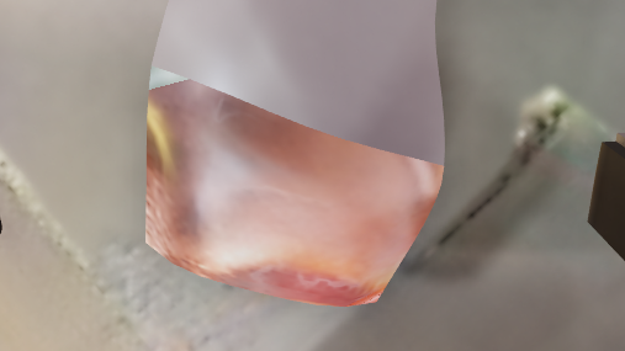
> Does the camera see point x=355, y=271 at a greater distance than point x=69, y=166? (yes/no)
No
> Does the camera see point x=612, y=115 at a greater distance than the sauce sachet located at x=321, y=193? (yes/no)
Yes
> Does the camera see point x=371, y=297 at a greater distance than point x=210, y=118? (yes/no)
Yes
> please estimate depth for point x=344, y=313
Its depth is about 17.2 centimetres.
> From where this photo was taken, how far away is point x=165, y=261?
17.3 centimetres, roughly.
